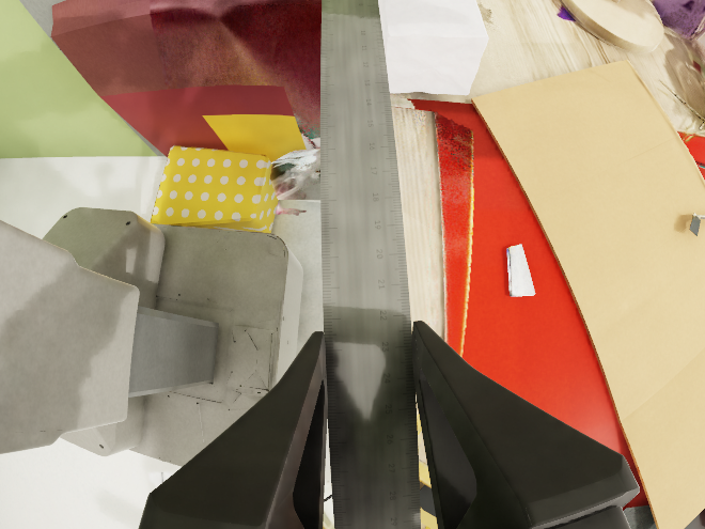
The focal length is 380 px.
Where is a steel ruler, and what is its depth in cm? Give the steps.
Position in the image: (376, 325)
Edge pixels: (321, 249), (404, 245)
Apparent size = sqrt((404 - 321)**2 + (249 - 245)**2) = 83 px
Physical size ~ 2.7 cm
Distance from the camera = focal length * physical size / apparent size = 380 * 2.7 / 83 = 12.4 cm
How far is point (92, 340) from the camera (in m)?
0.293
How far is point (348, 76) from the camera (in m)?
0.149
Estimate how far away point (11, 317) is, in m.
0.193
